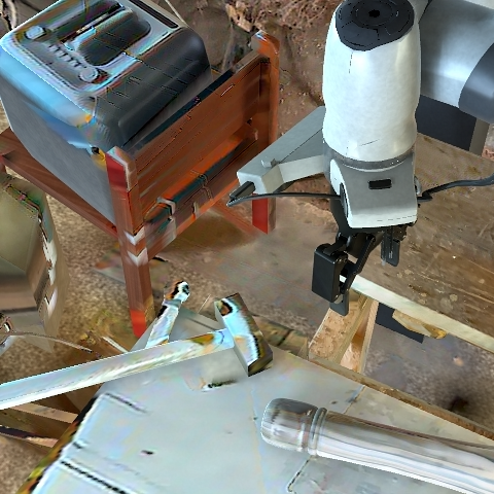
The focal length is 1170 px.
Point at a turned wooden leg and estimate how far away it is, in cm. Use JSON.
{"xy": [483, 462], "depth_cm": 127.7}
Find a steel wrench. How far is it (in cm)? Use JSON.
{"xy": [175, 293], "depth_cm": 147.9}
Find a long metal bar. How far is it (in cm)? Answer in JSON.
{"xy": [65, 380], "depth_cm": 138.4}
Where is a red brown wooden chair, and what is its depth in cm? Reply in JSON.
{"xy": [209, 146], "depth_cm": 218.2}
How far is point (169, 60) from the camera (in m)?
2.048
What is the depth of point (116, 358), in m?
1.399
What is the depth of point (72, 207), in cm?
221.9
